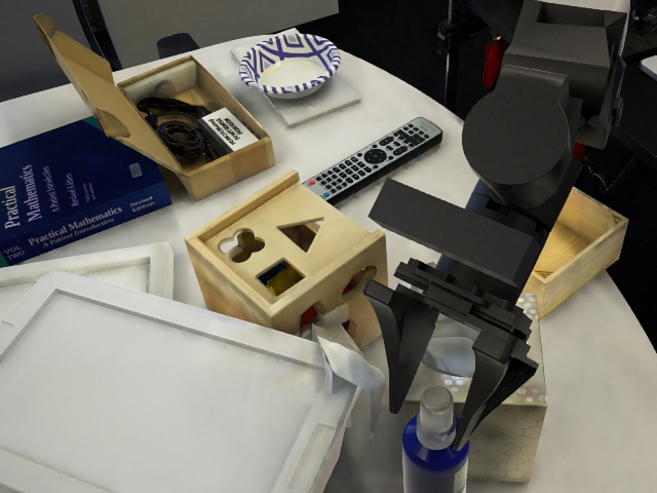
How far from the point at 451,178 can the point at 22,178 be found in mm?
551

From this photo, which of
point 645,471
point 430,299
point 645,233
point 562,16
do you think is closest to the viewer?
point 430,299

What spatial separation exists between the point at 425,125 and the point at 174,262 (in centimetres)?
37.6

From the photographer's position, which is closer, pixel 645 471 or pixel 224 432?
pixel 224 432

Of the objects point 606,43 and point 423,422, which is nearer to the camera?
point 606,43

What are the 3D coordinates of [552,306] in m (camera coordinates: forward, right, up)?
(0.798, 0.237, -0.063)

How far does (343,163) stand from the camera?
971mm

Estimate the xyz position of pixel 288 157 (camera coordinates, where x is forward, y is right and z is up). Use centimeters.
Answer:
(102.3, -5.4, 12.0)

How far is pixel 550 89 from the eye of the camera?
40.9 centimetres

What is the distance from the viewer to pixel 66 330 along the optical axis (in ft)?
2.28

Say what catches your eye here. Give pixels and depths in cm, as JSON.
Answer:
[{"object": "cardboard box", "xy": [190, 85], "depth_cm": 115.2}, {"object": "loose tissue", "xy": [354, 364], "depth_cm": 61.7}, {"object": "white square slab", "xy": [325, 102], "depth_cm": 108.8}, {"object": "power adapter", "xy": [230, 136], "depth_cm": 101.5}]

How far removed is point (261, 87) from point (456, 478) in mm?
663

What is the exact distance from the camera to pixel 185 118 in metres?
1.10

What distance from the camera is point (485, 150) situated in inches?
16.31

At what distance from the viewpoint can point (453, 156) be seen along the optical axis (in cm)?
99.3

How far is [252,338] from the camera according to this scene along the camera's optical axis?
26.01 inches

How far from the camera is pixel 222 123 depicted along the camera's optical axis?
40.79 inches

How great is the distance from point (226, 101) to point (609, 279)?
0.58 m
